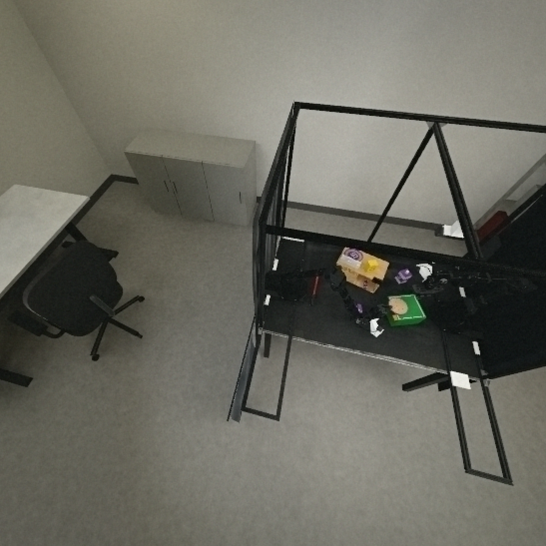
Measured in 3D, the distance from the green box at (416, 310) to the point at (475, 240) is three feet.
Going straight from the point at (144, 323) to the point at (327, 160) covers eight feet.
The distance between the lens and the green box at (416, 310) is five feet.
